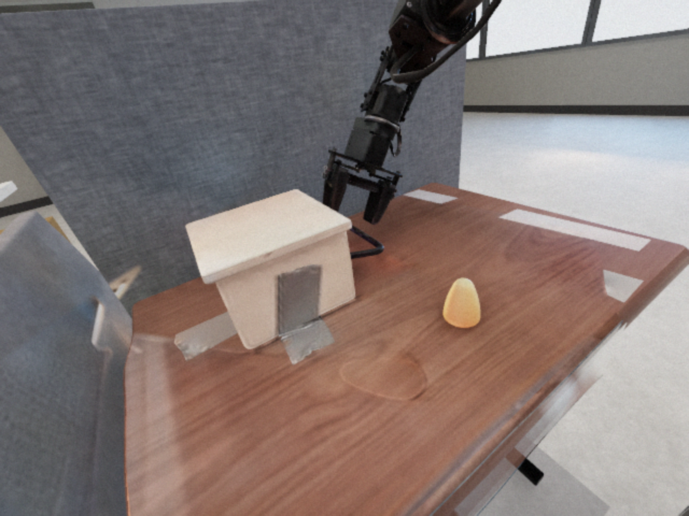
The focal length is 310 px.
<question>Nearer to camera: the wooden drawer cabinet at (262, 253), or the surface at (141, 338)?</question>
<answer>wooden drawer cabinet at (262, 253)</answer>
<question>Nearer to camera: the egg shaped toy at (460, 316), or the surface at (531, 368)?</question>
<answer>surface at (531, 368)</answer>
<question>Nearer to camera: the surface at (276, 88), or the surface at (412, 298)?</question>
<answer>surface at (412, 298)</answer>
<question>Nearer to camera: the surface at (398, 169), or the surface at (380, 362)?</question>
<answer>surface at (380, 362)</answer>
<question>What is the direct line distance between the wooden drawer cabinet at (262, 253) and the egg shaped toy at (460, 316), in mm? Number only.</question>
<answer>190</answer>
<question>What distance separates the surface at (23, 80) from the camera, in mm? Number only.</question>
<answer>292</answer>
